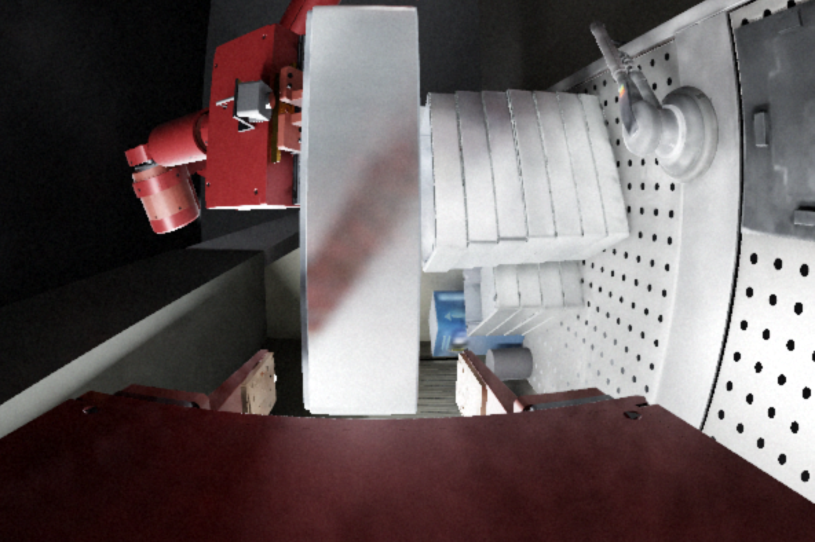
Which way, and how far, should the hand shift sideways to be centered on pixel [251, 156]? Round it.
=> Roughly 9cm to the left.
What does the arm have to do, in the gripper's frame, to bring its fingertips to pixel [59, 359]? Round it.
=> Shift 35cm to the left, 9cm down and 20cm forward.
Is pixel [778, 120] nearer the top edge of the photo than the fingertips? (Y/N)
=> Y.
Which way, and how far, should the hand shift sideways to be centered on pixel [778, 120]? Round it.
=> Roughly 38cm to the right.
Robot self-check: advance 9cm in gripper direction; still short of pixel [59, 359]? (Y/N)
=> Y
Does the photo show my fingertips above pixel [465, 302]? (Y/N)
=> N.
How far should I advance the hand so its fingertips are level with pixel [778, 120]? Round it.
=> Pixel [778, 120] is 9cm ahead.
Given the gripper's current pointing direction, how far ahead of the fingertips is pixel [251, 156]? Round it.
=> Roughly 13cm ahead of the tips.
